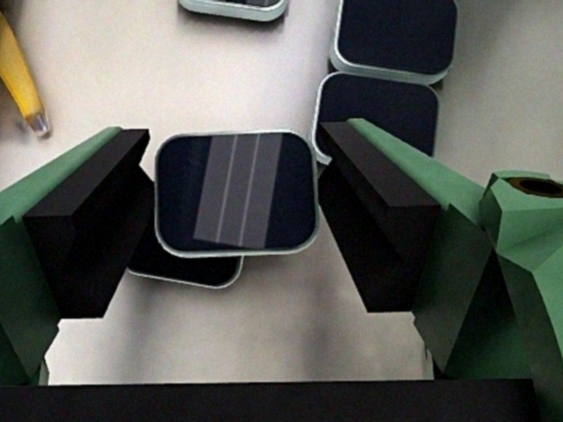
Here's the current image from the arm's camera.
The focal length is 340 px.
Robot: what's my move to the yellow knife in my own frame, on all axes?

0.096 metres to the left; 0.025 metres up; 0.063 metres forward

